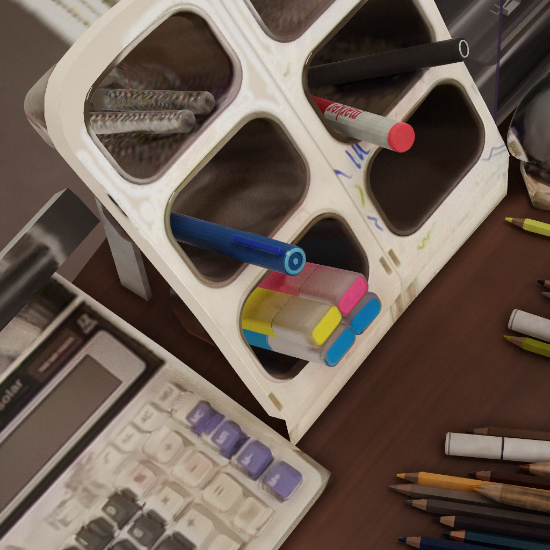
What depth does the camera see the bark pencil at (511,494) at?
The bark pencil at (511,494) sits 28.2 inches from the camera.
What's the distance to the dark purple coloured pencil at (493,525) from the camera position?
The scene depth at the dark purple coloured pencil at (493,525) is 28.3 inches.
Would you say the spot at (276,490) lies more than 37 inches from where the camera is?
no
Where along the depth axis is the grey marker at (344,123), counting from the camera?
From the viewpoint of this photo, the grey marker at (344,123) is 28.9 inches away.
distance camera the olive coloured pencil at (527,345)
Measured from the camera, the olive coloured pencil at (527,345) is 30.5 inches away.
